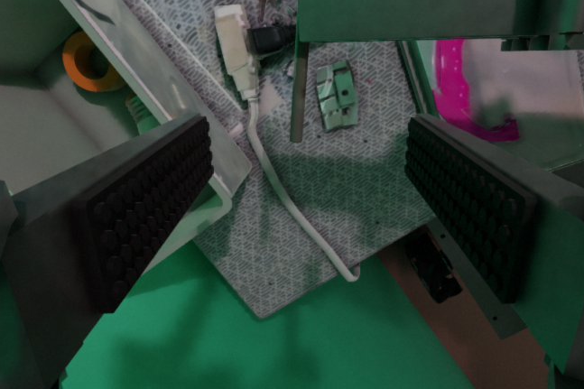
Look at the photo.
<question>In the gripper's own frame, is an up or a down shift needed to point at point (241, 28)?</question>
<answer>Up.</answer>
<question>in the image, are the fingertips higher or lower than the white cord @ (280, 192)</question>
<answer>Higher.</answer>
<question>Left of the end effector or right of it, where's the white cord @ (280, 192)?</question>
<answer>Left.</answer>
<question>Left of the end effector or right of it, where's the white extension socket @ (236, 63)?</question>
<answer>Left.</answer>
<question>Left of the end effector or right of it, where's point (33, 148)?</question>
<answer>Left.</answer>
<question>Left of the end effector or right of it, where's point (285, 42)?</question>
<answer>Left.</answer>
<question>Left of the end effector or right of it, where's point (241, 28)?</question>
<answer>Left.</answer>
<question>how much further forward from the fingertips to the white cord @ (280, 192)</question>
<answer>0.16 m.</answer>
